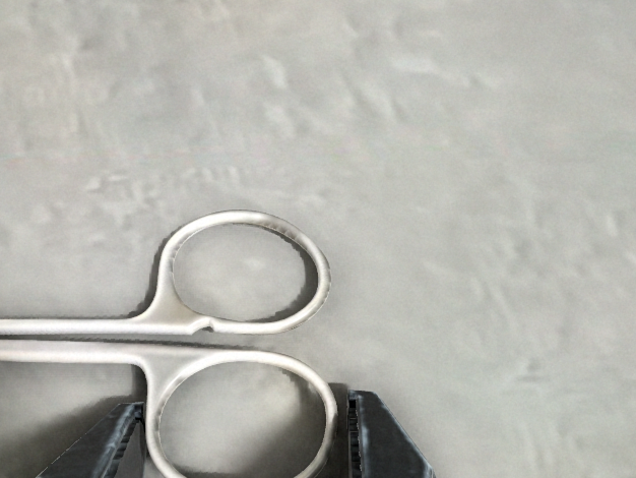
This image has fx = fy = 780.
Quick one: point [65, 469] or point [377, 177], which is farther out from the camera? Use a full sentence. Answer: Comparing how far point [377, 177] and point [65, 469] are from the camera, the farther is point [377, 177].
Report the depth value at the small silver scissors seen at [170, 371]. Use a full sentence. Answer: The scene depth at the small silver scissors seen at [170, 371] is 10.0 centimeters.
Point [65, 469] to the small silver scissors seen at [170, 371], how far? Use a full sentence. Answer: A straight line from point [65, 469] to the small silver scissors seen at [170, 371] would be 1.9 centimeters long.
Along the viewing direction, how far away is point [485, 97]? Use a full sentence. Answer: The z-distance from the camera to point [485, 97] is 12.3 centimeters.
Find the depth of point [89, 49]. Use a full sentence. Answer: The image puts point [89, 49] at a depth of 12.9 centimeters.
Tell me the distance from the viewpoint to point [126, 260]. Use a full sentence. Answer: The range from the camera to point [126, 260] is 11.3 centimeters.
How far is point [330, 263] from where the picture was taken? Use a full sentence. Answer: In this image, the depth of point [330, 263] is roughly 11.2 centimeters.
